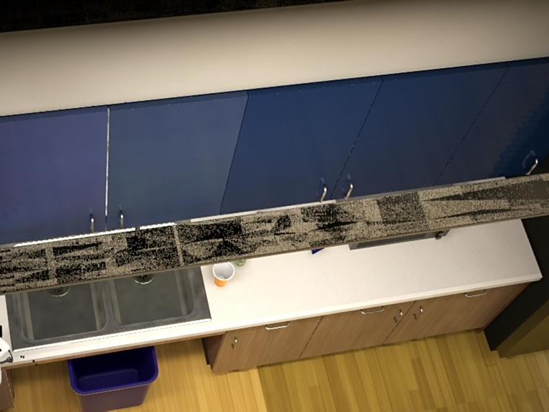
Checking: how far is the cupboard door near column 309, row 140 from my camera right now in m? Format: JSON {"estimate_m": 3.43}
closest to cam between point column 400, row 317 and point column 258, row 192? Format: JSON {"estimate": "point column 258, row 192"}
Please compute the straight-line distance between the low door near column 412, row 308 and the cupboard door near column 309, row 140. In m, please. Format: JSON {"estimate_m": 1.52}
How far is the low door near column 412, row 308 from me, looking through this camera in m? Format: JSON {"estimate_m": 4.66}
Which is nearer in depth, point column 159, row 30 or point column 75, row 354? Format: JSON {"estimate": "point column 159, row 30"}
Checking: how far is point column 39, row 295 from my camera right now in m? Format: JSON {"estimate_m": 4.27}
Quick one: depth of point column 141, row 277 in m? Format: JSON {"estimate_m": 4.43}
How far would I have to move to get from point column 75, row 354 to point column 327, row 271 in a straight line in m? Format: JSON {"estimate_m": 1.16}
